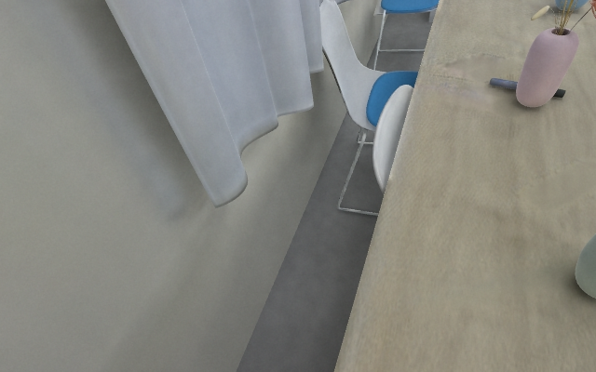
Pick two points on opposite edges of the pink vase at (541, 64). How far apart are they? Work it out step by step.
Actual size ≈ 7.6 cm
Opposite edges: (526, 57), (564, 76)
Size in the image = √((564 − 526)² + (76 − 57)²) = 42 px
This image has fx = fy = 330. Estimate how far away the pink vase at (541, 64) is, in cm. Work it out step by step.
Depth = focal length × actual size / size in the image = 330 × 7.6 / 42 = 59.7 cm
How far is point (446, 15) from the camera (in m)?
1.026
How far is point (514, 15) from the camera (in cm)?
96.3
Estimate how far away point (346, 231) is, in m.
1.454
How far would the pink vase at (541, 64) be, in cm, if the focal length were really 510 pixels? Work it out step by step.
Depth = focal length × actual size / size in the image = 510 × 7.6 / 42 = 92.3 cm
